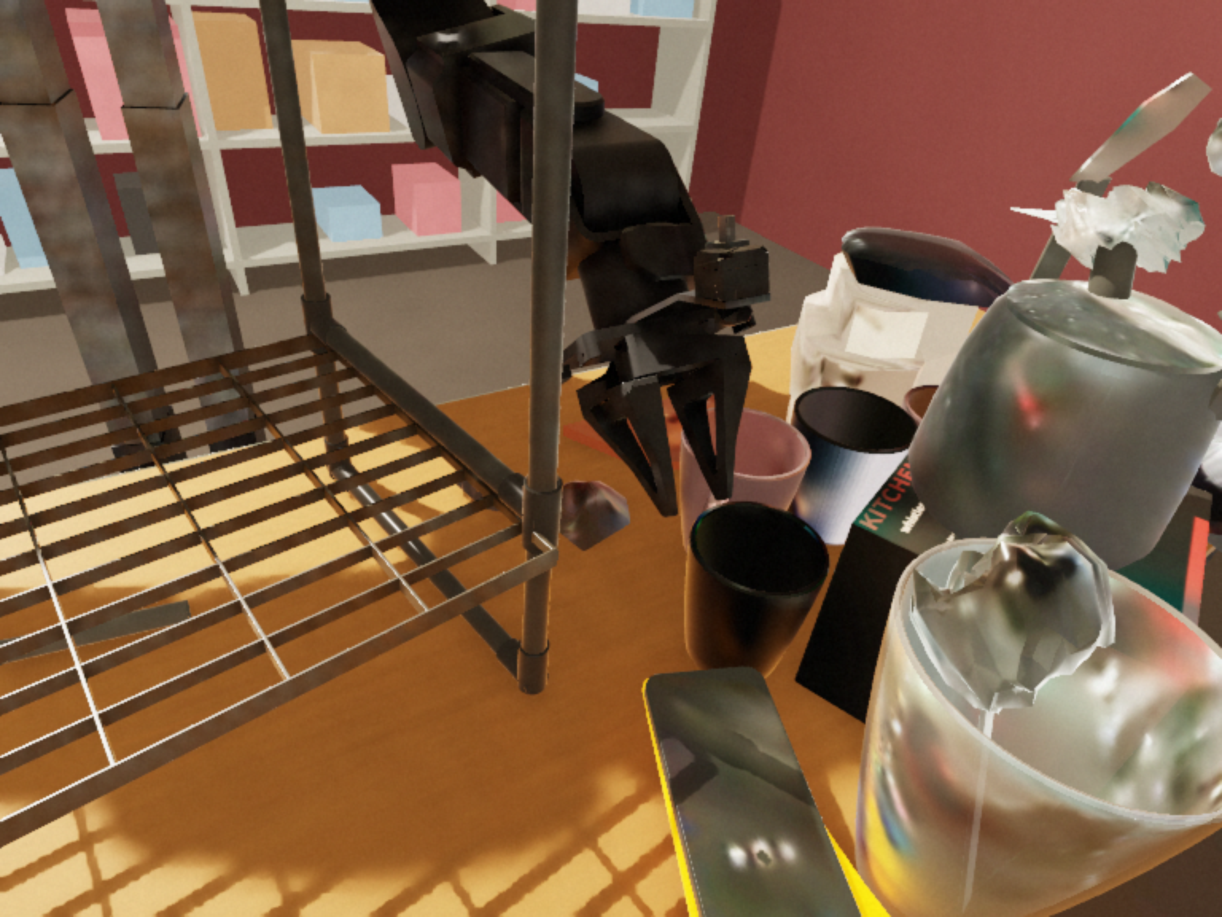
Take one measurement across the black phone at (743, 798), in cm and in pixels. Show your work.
Actual span ≈ 7.1 cm
Endpoints: (673, 816), (806, 783)
Span in the image = √((806 − 673)² + (816 − 783)²) = 137 px
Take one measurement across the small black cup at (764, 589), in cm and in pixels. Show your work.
Actual span ≈ 7.5 cm
Endpoints: (686, 580), (817, 596)
Span in the image = √((817 − 686)² + (596 − 580)²) = 132 px
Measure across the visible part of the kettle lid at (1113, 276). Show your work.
Actual span ≈ 8.0 cm
Endpoints: (1113, 186), (1113, 362)
Span in the image = 362 − 186 = 176 px
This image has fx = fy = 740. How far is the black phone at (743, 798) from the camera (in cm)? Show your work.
Depth = focal length × actual span / span in the image = 740 × 7.1 / 137 = 38.4 cm
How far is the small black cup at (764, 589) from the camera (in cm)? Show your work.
Depth = focal length × actual span / span in the image = 740 × 7.5 / 132 = 42.0 cm
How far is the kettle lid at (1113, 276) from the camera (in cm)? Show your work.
Depth = focal length × actual span / span in the image = 740 × 8.0 / 176 = 33.6 cm
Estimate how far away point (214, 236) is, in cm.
75.5
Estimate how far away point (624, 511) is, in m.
0.585
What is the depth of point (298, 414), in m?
0.436
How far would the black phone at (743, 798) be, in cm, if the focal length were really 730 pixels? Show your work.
Depth = focal length × actual span / span in the image = 730 × 7.1 / 137 = 37.8 cm
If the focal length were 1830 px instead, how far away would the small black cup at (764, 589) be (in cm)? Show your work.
Depth = focal length × actual span / span in the image = 1830 × 7.5 / 132 = 104.0 cm
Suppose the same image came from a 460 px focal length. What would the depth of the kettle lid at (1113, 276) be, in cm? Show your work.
Depth = focal length × actual span / span in the image = 460 × 8.0 / 176 = 20.9 cm
